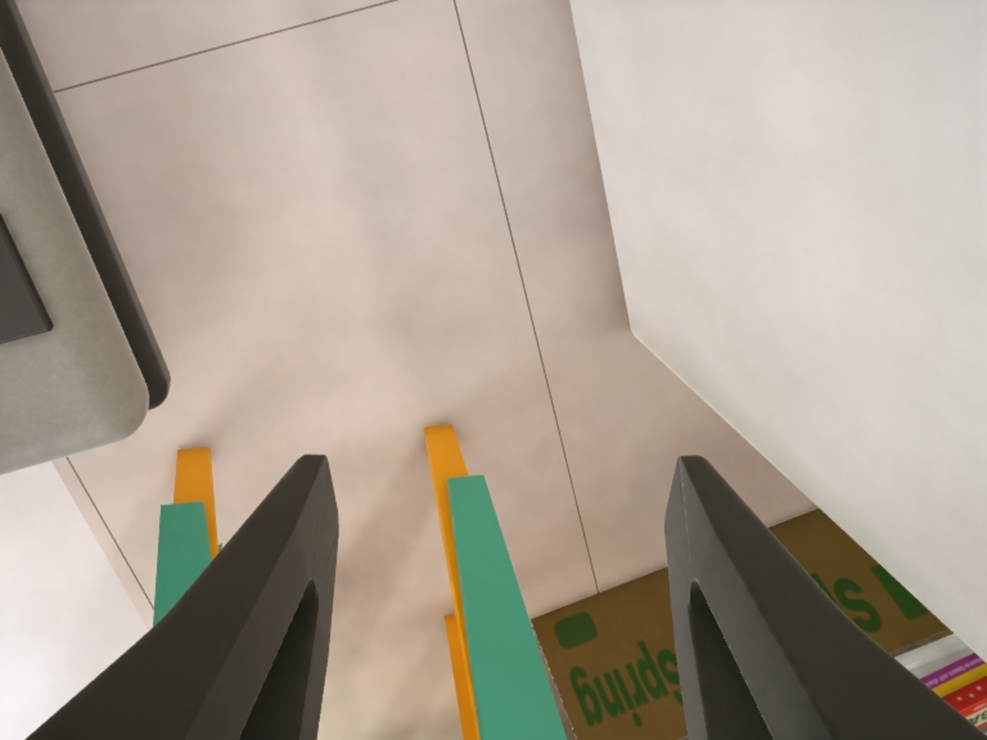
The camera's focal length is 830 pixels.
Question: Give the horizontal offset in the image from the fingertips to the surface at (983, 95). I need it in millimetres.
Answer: 234 millimetres to the right.

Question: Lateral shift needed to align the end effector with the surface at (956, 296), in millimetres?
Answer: 257 millimetres to the right.

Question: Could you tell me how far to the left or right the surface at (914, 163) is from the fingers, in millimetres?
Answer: 233 millimetres to the right.

